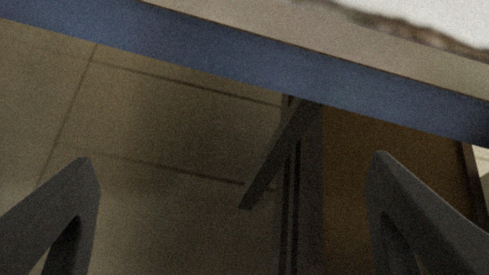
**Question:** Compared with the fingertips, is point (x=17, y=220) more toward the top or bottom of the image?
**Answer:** Point (x=17, y=220) is closer to the bottom edge than the fingertips.

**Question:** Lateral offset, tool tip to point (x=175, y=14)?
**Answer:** About 2.5 cm to the left, I think.

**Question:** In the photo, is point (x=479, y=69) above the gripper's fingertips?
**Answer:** Yep.

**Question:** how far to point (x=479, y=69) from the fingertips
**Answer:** I'd put it at 12.4 cm.

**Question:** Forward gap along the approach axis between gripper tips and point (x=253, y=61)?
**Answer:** Estimated 8.8 cm.

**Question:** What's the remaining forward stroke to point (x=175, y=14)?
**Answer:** Roughly 8.7 cm.

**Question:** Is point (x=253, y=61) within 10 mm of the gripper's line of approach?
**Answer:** Nope

